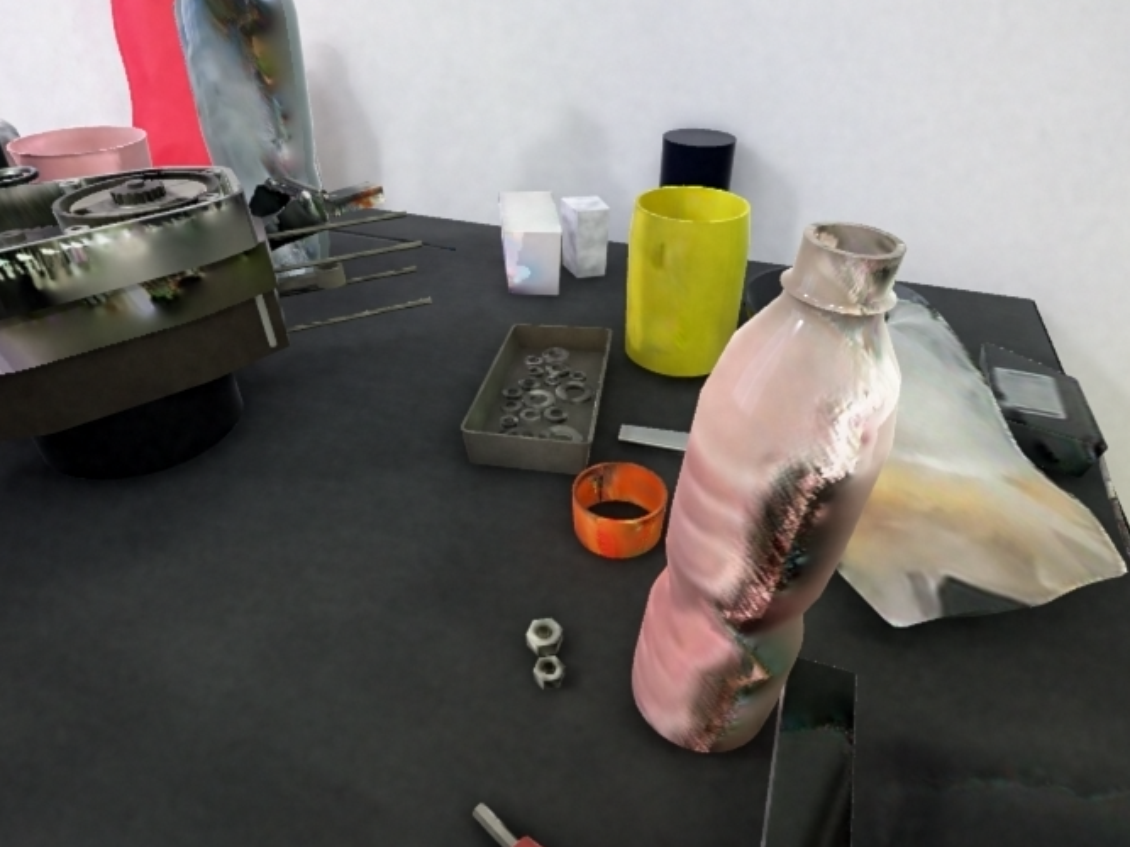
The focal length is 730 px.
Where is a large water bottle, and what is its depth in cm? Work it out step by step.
Location: (241, 104)
Opposite edges: (183, 56), (299, 34)
Apparent span = √((299 - 183)² + (56 - 34)²) = 118 px
Actual span ≈ 8.7 cm
Distance = focal length · actual span / apparent span = 730 · 8.7 / 118 = 53.8 cm
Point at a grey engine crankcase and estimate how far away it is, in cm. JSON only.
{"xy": [97, 327], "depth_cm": 37.7}
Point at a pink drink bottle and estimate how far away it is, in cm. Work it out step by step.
Location: (768, 449)
Opposite edges: (688, 445), (857, 522)
Apparent span = √((857 - 688)² + (522 - 445)²) = 186 px
Actual span ≈ 5.6 cm
Distance = focal length · actual span / apparent span = 730 · 5.6 / 186 = 22.0 cm
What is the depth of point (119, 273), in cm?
36.9
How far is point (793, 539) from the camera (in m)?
0.218
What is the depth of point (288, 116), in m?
0.583
